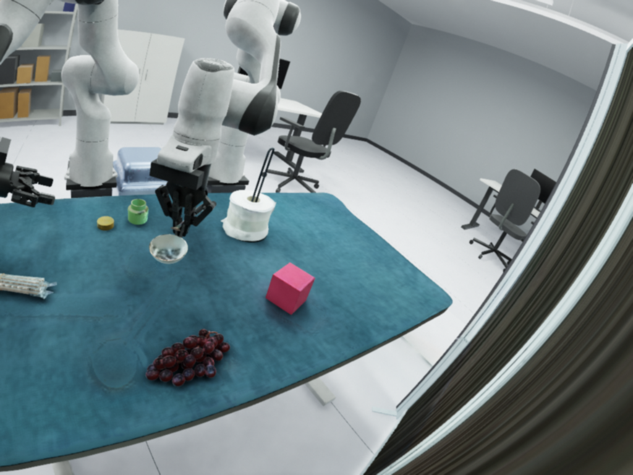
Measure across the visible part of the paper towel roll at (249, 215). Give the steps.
Physical size ≈ 12.0 cm
Edge pixels: (228, 210), (268, 221)
Size in the image = √((268 - 228)² + (221 - 210)²) = 41 px
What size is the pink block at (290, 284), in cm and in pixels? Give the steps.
Physical size ≈ 9.8 cm
Edge pixels: (278, 306), (300, 269)
Size in the image = √((300 - 278)² + (306 - 269)²) = 43 px
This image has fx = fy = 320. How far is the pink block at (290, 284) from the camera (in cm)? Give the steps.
Distance = focal length × physical size / size in the image = 320 × 9.8 / 43 = 72.9 cm
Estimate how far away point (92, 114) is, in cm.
71.8
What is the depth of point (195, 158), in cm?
47.7
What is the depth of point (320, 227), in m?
1.100
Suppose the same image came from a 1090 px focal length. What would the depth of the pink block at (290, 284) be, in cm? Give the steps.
Distance = focal length × physical size / size in the image = 1090 × 9.8 / 43 = 248.4 cm
